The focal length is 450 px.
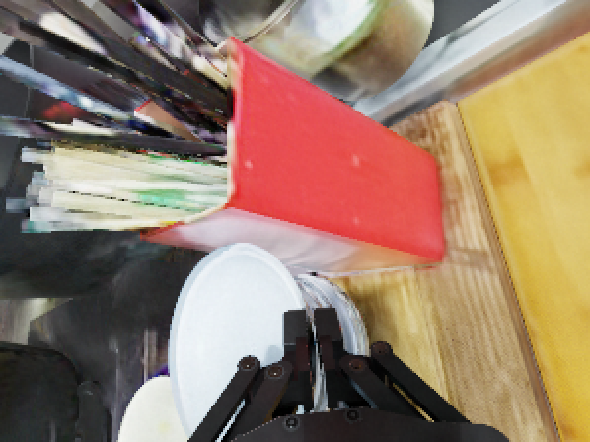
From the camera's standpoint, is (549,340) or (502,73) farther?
(502,73)

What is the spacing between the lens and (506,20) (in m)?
0.262

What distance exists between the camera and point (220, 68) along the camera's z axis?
17.2 cm

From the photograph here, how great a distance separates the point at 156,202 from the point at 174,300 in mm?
296

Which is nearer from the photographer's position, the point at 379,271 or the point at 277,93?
the point at 277,93

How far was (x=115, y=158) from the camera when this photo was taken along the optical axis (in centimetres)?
18.3

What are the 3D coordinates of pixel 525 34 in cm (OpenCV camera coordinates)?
(13.9, -11.4, 26.2)

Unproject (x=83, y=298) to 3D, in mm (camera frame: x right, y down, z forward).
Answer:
(-256, 90, 546)

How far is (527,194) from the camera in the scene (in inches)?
10.43

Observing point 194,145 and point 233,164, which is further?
point 194,145

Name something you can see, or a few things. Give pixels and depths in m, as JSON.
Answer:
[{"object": "red chopstick holder", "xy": [369, 198], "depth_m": 0.224}]

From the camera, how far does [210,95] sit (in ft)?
0.522

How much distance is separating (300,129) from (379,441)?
12.2cm

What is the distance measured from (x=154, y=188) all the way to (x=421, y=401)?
123mm

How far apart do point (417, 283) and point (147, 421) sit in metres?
0.251

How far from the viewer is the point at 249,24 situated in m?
0.315

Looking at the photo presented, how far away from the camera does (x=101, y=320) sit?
502 millimetres

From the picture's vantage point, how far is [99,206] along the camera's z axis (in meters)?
0.169
